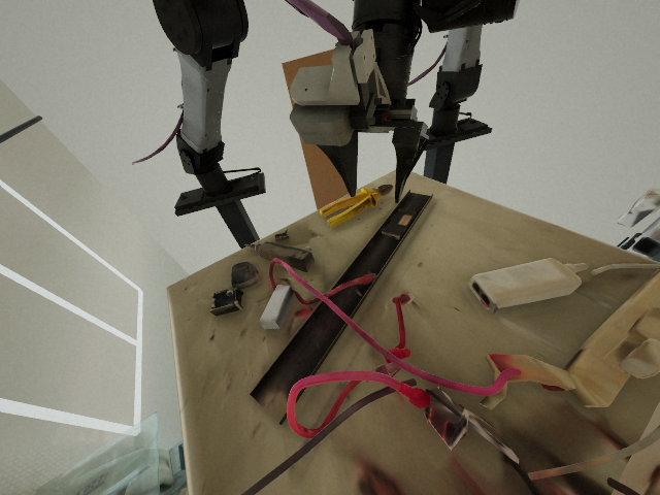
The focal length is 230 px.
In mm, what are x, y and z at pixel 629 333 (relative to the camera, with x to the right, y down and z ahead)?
(271, 78, 212)

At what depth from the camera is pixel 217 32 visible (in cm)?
29.8

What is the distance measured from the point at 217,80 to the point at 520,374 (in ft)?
1.726

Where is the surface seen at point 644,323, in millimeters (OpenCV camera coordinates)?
(277, 67, 207)

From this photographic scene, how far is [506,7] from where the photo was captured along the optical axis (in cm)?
16.1

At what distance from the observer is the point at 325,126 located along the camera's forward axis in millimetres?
158

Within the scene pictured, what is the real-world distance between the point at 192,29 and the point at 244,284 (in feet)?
1.076

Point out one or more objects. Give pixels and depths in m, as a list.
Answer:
- red cable (390, 354): 0.218 m
- yellow handled cutting pliers (359, 198): 0.475 m
- black plastic clip housing (224, 302): 0.345 m
- white power adapter (522, 277): 0.270 m

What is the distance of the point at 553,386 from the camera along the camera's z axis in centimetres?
20.5

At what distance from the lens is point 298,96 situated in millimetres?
162

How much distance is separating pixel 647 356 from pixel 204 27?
54.4cm

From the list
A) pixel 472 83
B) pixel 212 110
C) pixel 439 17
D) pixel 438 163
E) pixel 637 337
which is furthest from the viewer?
pixel 438 163

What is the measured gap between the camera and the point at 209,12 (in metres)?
0.281

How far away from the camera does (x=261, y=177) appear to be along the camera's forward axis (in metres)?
0.632

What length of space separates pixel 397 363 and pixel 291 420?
0.102 meters

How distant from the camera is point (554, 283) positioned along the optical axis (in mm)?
258

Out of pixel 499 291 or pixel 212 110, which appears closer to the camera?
pixel 499 291

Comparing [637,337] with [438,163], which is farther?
[438,163]
